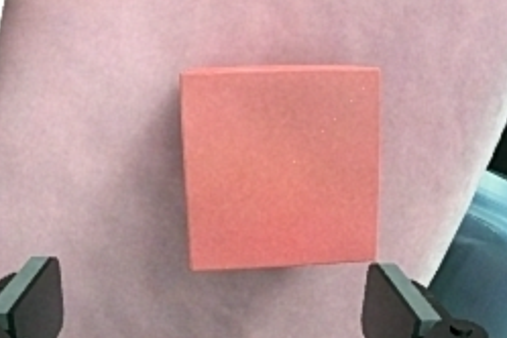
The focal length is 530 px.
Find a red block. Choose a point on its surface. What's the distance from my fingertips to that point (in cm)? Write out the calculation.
Where the fingertips would meet: at (213, 285), depth ~ 15.0 cm
Red block: at (292, 137), depth ~ 18.6 cm
Ahead = object depth - fingertip depth = 18.6 - 15.0 = 3.6 cm
Right of the fingertips ~ 2.7 cm
Down from the fingertips ~ -4.6 cm
Distance = sqrt(ahead**2 + right**2 + down**2) = sqrt(3.6**2 + 2.7**2 + (-4.6)**2) = 6.4 cm
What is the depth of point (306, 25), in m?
0.240
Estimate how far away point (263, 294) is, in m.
0.274
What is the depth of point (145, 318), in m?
0.275
